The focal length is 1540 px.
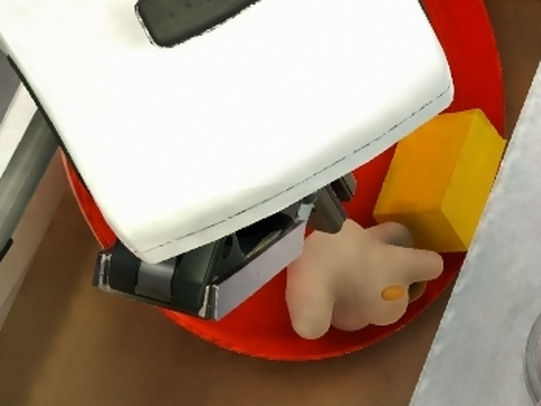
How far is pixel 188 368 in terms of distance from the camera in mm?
565

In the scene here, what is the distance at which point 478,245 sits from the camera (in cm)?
48.4

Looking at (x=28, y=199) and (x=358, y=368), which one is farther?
(x=358, y=368)

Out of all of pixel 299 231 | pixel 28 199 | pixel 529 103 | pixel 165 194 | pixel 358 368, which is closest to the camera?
pixel 165 194

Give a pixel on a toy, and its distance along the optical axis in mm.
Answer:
(358, 290), 535 mm

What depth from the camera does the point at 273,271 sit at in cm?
39.9

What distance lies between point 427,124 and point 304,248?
7.4 cm

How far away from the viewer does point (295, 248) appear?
1.355 ft

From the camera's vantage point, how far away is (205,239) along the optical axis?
261 millimetres

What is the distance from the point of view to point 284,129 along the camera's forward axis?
25.0 cm

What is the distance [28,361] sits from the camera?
55.9 cm

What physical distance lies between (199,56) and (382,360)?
33.6 cm

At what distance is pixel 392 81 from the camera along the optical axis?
251 mm

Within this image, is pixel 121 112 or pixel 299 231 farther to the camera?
pixel 299 231

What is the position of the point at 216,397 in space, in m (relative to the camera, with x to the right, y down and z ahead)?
(-0.020, 0.071, 0.564)

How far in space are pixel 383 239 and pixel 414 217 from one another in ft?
0.04

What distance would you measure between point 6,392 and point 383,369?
0.454ft

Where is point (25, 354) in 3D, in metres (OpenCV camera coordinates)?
(-0.089, 0.055, 0.560)
